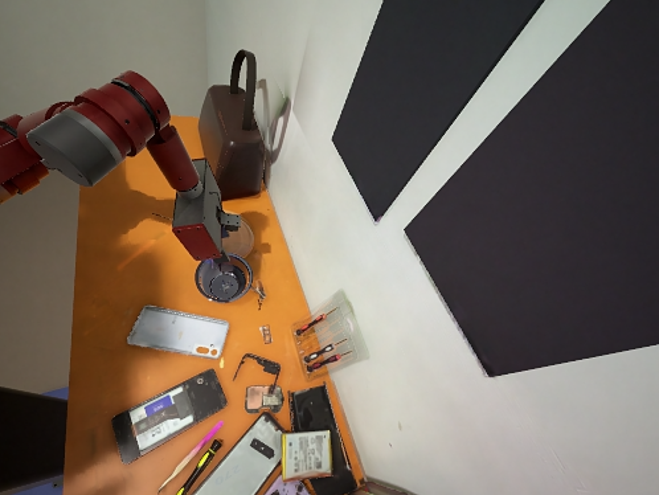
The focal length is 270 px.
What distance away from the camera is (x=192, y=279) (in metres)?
0.563

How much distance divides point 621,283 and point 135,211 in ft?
2.578

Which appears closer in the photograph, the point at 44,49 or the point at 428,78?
the point at 428,78

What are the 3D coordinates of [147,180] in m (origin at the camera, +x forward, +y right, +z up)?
(0.672, -0.480, 0.167)

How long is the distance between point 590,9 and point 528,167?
87 millimetres

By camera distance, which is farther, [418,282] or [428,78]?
[418,282]

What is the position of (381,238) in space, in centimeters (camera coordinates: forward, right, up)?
(36.6, 6.6, 0.8)

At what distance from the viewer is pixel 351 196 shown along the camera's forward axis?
420mm

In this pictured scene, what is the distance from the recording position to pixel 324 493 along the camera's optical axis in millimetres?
425

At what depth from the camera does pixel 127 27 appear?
130.5 centimetres

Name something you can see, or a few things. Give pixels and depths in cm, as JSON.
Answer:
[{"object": "clear blister pack", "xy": [327, 347], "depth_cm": 48.6}, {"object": "dark brown bag", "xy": [225, 143], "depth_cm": 63.6}, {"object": "black phone back shell", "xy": [314, 408], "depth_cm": 49.6}, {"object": "grey phone display panel", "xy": [233, 486], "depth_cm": 38.5}]

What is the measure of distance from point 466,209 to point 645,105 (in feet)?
0.359

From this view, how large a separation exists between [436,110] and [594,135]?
12.6cm

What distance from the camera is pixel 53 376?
89.3cm

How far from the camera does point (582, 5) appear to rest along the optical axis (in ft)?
0.605

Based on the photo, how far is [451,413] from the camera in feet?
0.949

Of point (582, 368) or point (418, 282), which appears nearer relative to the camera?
point (582, 368)

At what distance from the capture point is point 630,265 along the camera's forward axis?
6.52 inches
